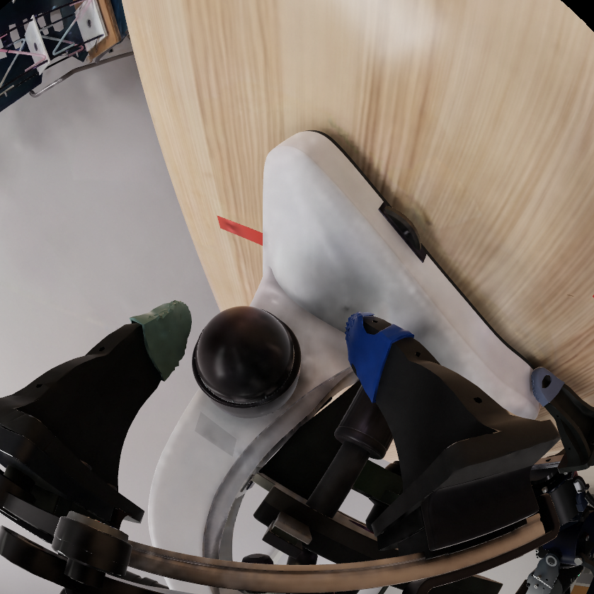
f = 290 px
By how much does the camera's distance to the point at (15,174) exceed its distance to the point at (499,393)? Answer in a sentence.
The camera's distance to the point at (15,174) is greater than its distance to the point at (499,393) by 390 mm.
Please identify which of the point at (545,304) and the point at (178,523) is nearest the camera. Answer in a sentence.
In this photo, of the point at (545,304) and the point at (178,523), the one closer to the camera is the point at (178,523).
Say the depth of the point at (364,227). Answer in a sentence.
From where the picture was taken, the point at (364,227) is about 152 mm away.
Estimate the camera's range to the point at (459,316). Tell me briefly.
The depth of the point at (459,316) is 168 mm.
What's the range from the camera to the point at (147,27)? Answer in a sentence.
The camera sees the point at (147,27) at a depth of 138 mm.
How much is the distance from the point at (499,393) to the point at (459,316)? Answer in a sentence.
The point at (459,316) lies at a distance from the point at (499,393) of about 61 mm.
